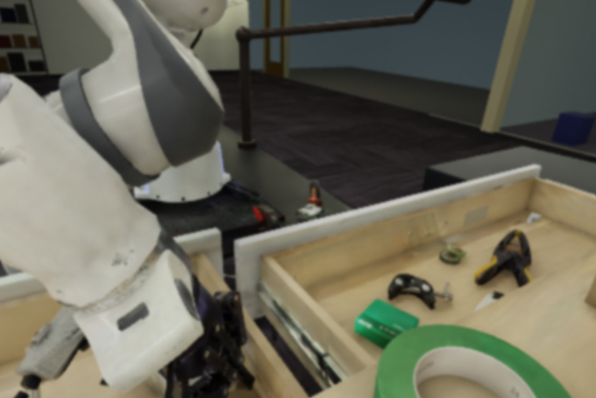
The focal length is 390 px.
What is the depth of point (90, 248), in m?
0.239
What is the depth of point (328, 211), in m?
0.781
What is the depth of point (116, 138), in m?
0.286
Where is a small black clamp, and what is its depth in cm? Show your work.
Pixel: (421, 285)
Opposite edges: (389, 285), (452, 299)
Span in the image = √((452 - 389)² + (299 - 285)²) = 65 px
Physical span ≈ 9.5 cm
Depth = focal length · physical span / span in the image = 390 · 9.5 / 65 = 57.0 cm
